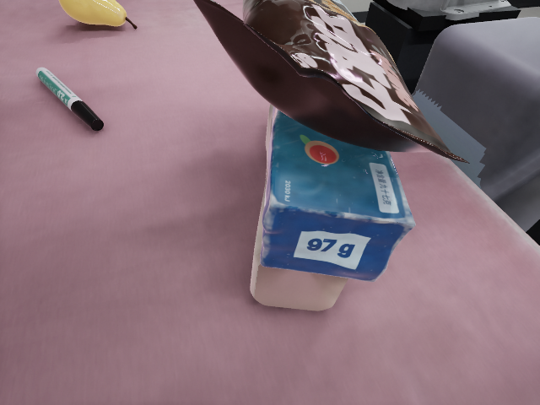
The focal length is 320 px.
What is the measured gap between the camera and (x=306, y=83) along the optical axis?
0.099 meters

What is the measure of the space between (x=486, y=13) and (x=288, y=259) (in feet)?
2.152

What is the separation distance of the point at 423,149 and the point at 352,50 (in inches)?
2.25

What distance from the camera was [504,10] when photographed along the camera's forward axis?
0.565 metres

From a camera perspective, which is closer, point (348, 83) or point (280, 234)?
point (348, 83)

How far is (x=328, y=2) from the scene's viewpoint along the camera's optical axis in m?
0.185

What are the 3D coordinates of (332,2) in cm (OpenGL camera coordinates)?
(3.7, 12.0, -19.1)

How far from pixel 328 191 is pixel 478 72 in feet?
1.477

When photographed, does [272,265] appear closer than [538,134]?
Yes

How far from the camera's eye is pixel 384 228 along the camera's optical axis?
0.124 m

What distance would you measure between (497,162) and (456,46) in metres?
0.180

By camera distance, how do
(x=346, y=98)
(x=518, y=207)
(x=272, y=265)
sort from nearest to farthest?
(x=346, y=98) → (x=272, y=265) → (x=518, y=207)

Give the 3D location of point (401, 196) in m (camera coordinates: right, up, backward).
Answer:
(0.053, 0.003, -0.130)

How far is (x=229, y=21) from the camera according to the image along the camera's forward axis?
0.306ft

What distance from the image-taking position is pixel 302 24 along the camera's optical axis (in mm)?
135

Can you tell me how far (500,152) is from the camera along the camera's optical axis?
1.470 feet

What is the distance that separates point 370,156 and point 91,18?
516 mm

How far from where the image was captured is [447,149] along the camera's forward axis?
0.104m

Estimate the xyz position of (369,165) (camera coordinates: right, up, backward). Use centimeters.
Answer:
(4.4, 1.6, -14.1)

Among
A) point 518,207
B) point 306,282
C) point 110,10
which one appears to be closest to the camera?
point 306,282

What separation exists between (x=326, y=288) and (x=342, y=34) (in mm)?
130

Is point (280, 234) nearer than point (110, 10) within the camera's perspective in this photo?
Yes

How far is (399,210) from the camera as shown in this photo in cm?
12.4
